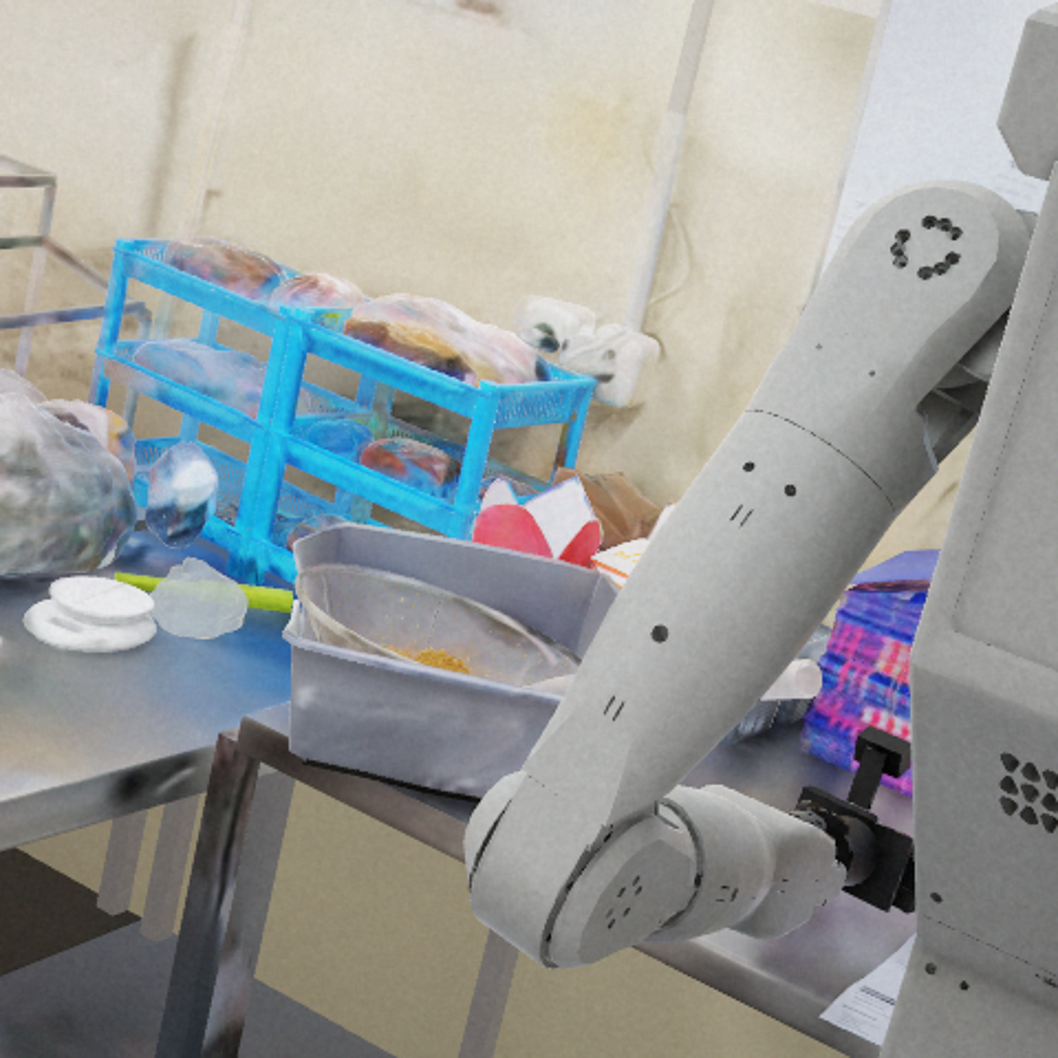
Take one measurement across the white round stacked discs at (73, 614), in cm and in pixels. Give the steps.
Actual span ≈ 12.6 cm
Opposite edges: (26, 614), (149, 614)
Span in the image = 149 - 26 = 123 px
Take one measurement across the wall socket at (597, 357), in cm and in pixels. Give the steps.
Actual span ≈ 17.9 cm
Opposite edges: (513, 318), (649, 381)
Span in the image = √((649 - 513)² + (381 - 318)²) = 150 px
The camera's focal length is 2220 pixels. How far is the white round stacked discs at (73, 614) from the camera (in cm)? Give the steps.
Depth = focal length × actual span / span in the image = 2220 × 12.6 / 123 = 227.4 cm
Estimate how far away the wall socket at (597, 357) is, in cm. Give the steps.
Depth = focal length × actual span / span in the image = 2220 × 17.9 / 150 = 264.9 cm
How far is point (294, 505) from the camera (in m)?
2.780
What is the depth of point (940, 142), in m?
2.305
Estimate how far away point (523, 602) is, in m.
2.262
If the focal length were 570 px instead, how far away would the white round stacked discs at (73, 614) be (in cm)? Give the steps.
Depth = focal length × actual span / span in the image = 570 × 12.6 / 123 = 58.4 cm
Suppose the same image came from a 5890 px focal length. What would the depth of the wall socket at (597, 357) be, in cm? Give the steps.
Depth = focal length × actual span / span in the image = 5890 × 17.9 / 150 = 702.9 cm
